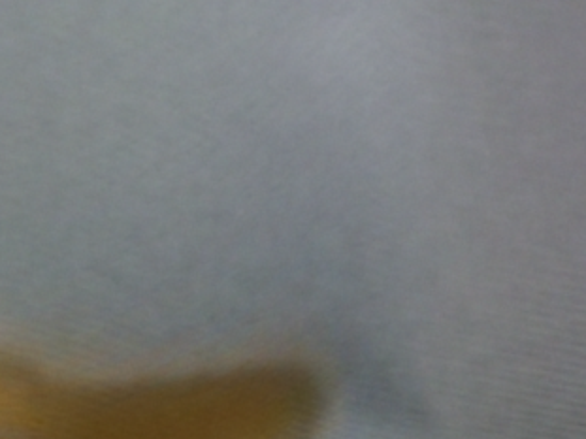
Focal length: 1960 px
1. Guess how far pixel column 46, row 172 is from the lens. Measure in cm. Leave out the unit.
21.8
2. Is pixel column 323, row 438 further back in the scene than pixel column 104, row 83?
Yes
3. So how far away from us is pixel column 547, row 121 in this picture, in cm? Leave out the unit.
22.7
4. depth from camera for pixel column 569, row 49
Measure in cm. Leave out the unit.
22.0
